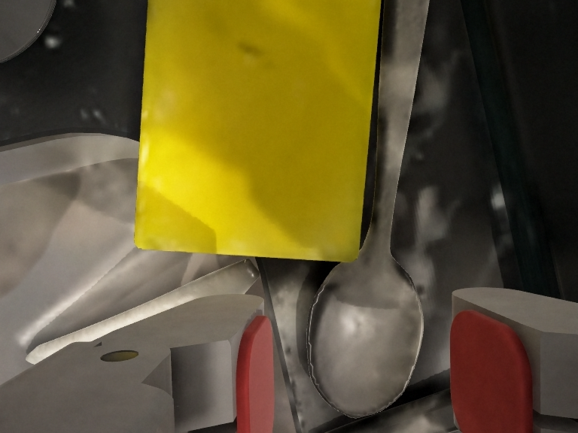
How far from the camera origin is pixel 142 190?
0.17m

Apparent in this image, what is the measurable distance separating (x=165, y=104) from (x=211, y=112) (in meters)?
0.01

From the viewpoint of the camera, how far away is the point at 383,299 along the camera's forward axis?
0.596ft

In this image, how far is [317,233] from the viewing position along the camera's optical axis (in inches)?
6.51

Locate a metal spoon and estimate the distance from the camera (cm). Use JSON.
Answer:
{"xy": [377, 343], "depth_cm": 18.4}

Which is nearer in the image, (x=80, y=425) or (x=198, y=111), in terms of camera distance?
(x=80, y=425)

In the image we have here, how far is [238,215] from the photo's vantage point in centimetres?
16.5

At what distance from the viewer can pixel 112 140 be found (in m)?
0.20

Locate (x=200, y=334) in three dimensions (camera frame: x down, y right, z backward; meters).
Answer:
(0.023, -0.017, -0.099)

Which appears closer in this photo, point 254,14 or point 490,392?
point 490,392

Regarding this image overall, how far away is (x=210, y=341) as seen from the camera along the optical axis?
94mm

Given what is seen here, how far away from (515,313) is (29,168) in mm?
209

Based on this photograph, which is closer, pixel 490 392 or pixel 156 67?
pixel 490 392

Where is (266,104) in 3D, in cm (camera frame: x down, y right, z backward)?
(-3.6, -0.7, -16.4)

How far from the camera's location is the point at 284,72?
0.537ft

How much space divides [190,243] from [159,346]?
8.1 cm

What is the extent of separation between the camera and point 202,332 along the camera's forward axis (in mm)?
100

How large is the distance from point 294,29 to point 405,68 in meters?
0.04
